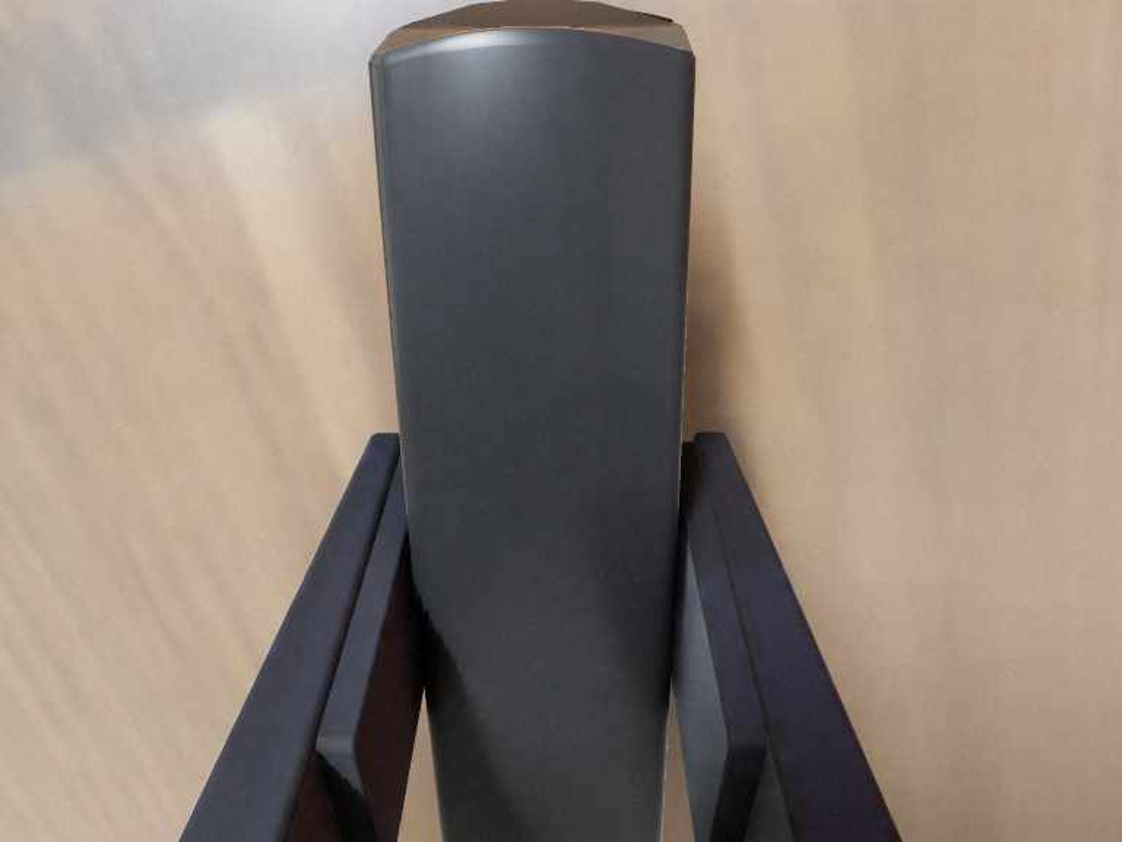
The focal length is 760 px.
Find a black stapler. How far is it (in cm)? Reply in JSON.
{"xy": [479, 208], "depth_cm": 6.0}
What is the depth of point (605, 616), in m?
0.076
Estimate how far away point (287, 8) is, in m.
0.106
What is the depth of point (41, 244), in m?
0.118
